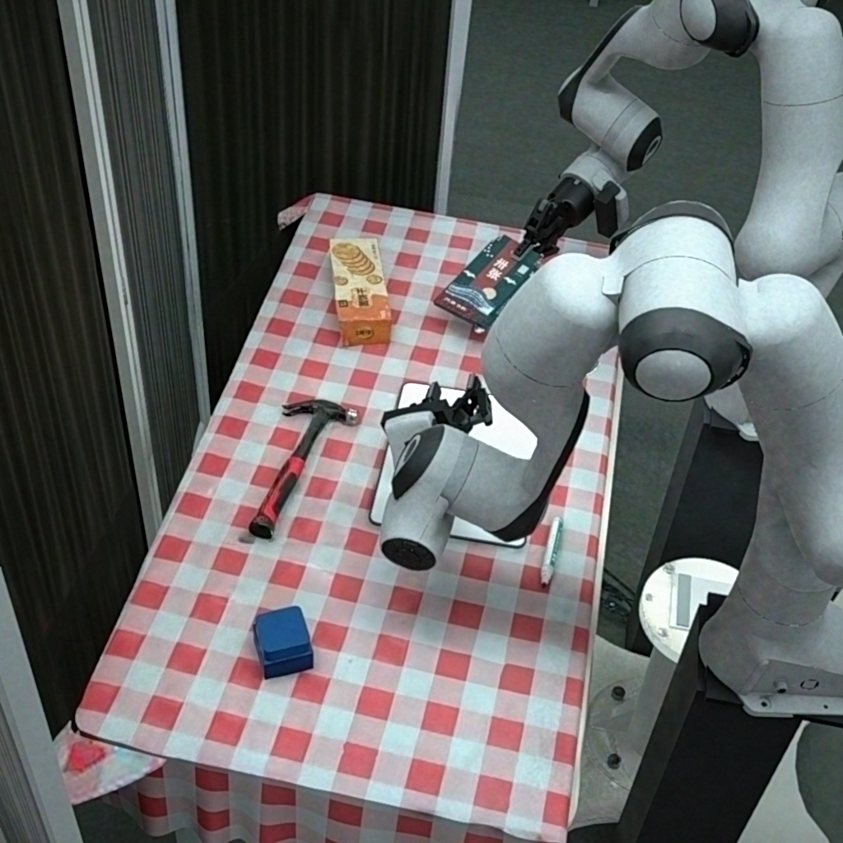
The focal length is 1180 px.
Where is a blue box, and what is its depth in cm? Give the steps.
Location: (280, 659)
Opposite edges: (274, 610), (290, 674)
Size in the image = sqrt((290 - 274)^2 + (674 - 610)^2) = 66 px
True size ≈ 8.4 cm
Distance from the camera = focal length * true size / size in the image = 1180 * 8.4 / 66 = 150.2 cm
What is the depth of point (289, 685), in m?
1.47
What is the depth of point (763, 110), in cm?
158.0
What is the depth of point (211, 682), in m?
1.47
